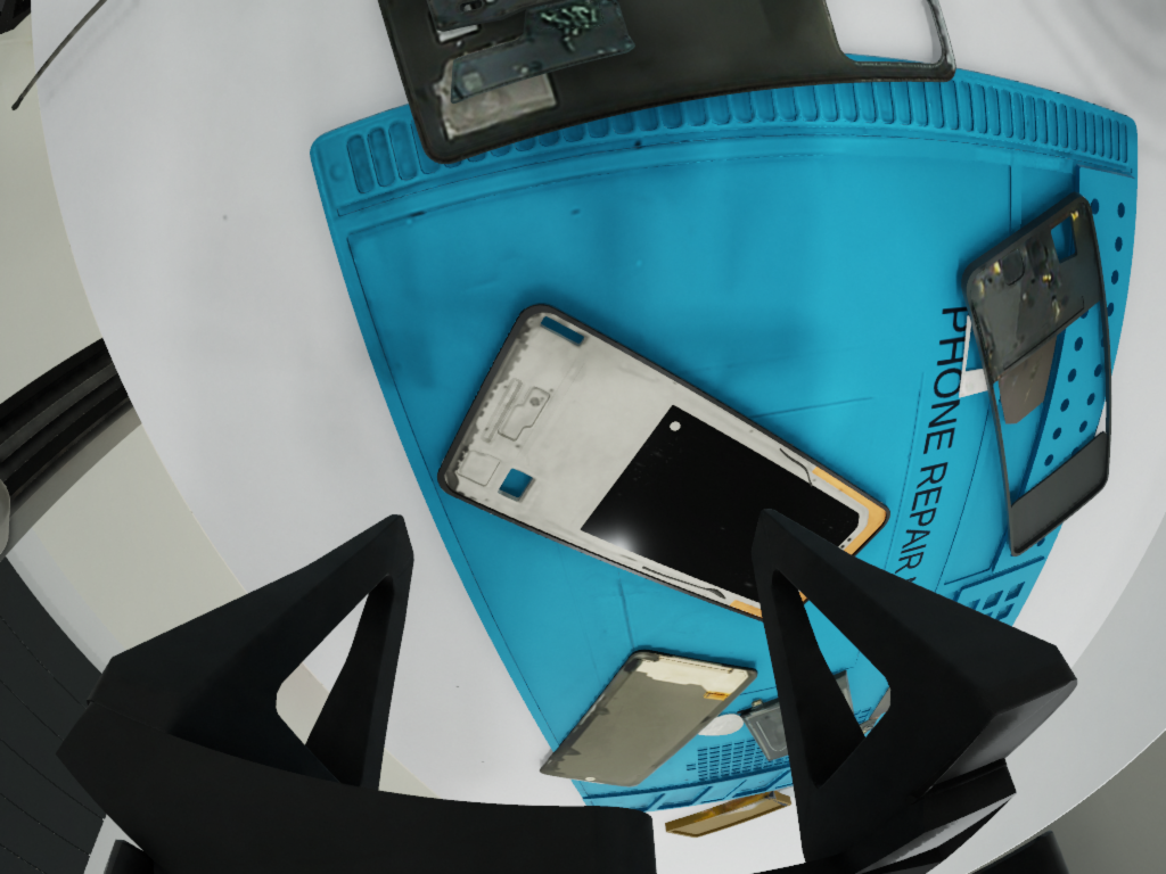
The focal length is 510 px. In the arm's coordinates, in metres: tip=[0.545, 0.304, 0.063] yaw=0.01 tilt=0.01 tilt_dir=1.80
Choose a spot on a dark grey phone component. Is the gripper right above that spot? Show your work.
Dark grey phone component: at (536, 48)
Where the gripper would land: (581, 439)
Error right in the image: about -0.009 m
Error up in the image: about 0.110 m
Image right, in the arm's axes = (cos(yaw), sin(yaw)) = (cos(0.01), sin(0.01)) = (1.000, 0.010)
Image up, in the arm's axes = (-sin(yaw), cos(yaw)) = (-0.010, 1.000)
Move = error right * image right + error up * image up = -0.009 * (1.000, 0.010) + 0.110 * (-0.010, 1.000) = (-0.010, 0.110) m
Target = tip + move = (0.545, 0.304) + (-0.010, 0.110) = (0.535, 0.414) m
Distance to move = sqrt((-0.010)^2 + 0.110^2) = 0.110 m
Lined up (within 0.02 m)? 0.110 >= 0.02, so no
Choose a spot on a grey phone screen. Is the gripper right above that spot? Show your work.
Grey phone screen: at (640, 718)
Where the gripper would land: (581, 439)
Error right in the image: about 0.028 m
Error up in the image: about -0.172 m
Image right, in the arm's axes = (cos(yaw), sin(yaw)) = (cos(0.01), sin(0.01)) = (1.000, 0.010)
Image up, in the arm's axes = (-sin(yaw), cos(yaw)) = (-0.010, 1.000)
Move = error right * image right + error up * image up = 0.028 * (1.000, 0.010) + (-0.172) * (-0.010, 1.000) = (0.030, -0.172) m
Target = tip + move = (0.545, 0.304) + (0.030, -0.172) = (0.575, 0.132) m
Distance to move = sqrt(0.030^2 + (-0.172)^2) = 0.175 m
Lined up (within 0.02 m)? 0.175 >= 0.02, so no
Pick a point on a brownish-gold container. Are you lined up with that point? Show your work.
Brownish-gold container: at (774, 802)
Where the gripper would land: (581, 439)
Error right in the image: about 0.158 m
Error up in the image: about -0.363 m
Image right, in the arm's axes = (cos(yaw), sin(yaw)) = (cos(0.01), sin(0.01)) = (1.000, 0.010)
Image up, in the arm's axes = (-sin(yaw), cos(yaw)) = (-0.010, 1.000)
Move = error right * image right + error up * image up = 0.158 * (1.000, 0.010) + (-0.363) * (-0.010, 1.000) = (0.162, -0.361) m
Target = tip + move = (0.545, 0.304) + (0.162, -0.361) = (0.707, -0.057) m
Distance to move = sqrt(0.162^2 + (-0.361)^2) = 0.396 m
Lined up (within 0.02 m)? 0.396 >= 0.02, so no
